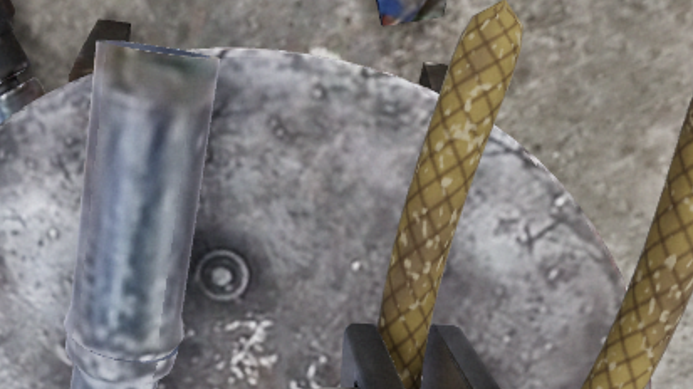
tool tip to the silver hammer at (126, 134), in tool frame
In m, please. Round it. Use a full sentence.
The arm brings its fingertips to the silver hammer at (126, 134) by translating the gripper 0.06 m left, 0.04 m up and 0.03 m forward.
